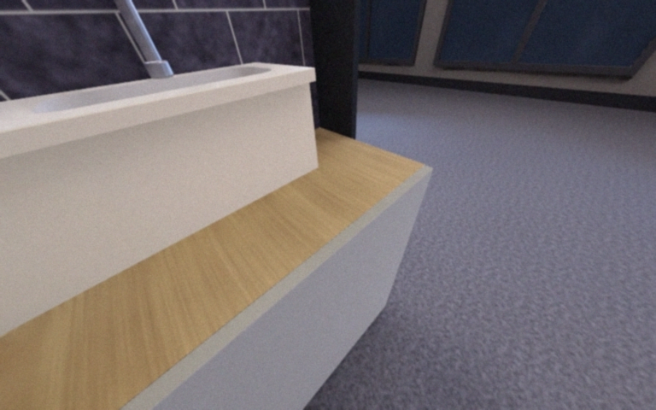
Give the depth of the spot at <649, 219> relative to the camera.
a: 214 centimeters
b: 76 centimeters
c: 128 centimeters
=> b: 76 centimeters
Is the spot at <412, 308> or the spot at <310, 369> the nearer one?
a: the spot at <412, 308>
b: the spot at <310, 369>
=> b: the spot at <310, 369>
Estimate how far from the lens the spot at <654, 350> is.
a: 27 centimeters
b: 47 centimeters
=> b: 47 centimeters
Give me the range from the camera to the spot at <602, 273>.
a: 177 centimeters
b: 36 centimeters
c: 62 centimeters
d: 105 centimeters
=> c: 62 centimeters
